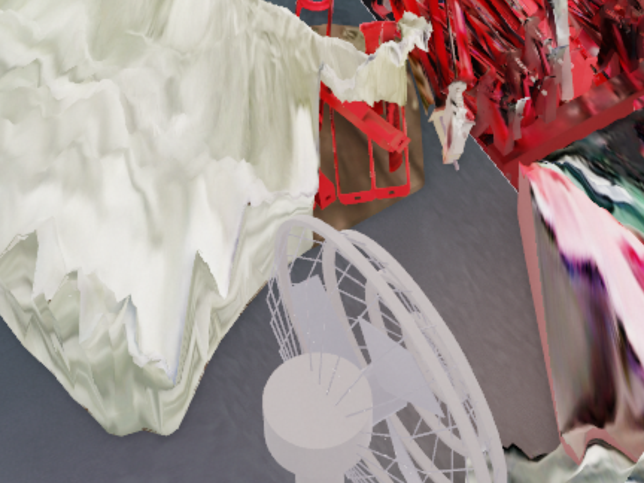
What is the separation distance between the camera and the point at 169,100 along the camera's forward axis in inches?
135.27

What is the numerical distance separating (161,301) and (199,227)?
12.3cm

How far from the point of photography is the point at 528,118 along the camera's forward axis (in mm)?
3629

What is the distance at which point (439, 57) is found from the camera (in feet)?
11.941

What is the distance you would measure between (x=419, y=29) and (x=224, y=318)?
1.686ft

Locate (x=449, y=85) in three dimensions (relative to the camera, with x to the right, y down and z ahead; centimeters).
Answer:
(18.2, -22.3, 358.0)

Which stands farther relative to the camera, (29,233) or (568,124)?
(568,124)

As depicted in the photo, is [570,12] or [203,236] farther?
[570,12]

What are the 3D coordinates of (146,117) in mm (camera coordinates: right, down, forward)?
(-237, -169, 3399)

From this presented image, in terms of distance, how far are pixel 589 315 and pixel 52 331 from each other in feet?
2.377

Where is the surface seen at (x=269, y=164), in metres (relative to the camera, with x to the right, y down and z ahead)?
(-0.072, -0.104, 3.406)

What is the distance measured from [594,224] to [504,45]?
14.19 inches

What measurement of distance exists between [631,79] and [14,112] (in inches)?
36.76

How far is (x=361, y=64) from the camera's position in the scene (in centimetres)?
340.8

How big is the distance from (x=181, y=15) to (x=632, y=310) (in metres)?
0.753

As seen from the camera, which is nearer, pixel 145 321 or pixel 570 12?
pixel 145 321

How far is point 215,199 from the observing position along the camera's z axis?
3.340m

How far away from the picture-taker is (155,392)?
327.5 centimetres

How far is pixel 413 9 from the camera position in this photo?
11.995 ft

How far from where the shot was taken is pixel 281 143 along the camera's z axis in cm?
342.4

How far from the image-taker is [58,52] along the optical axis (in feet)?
11.347
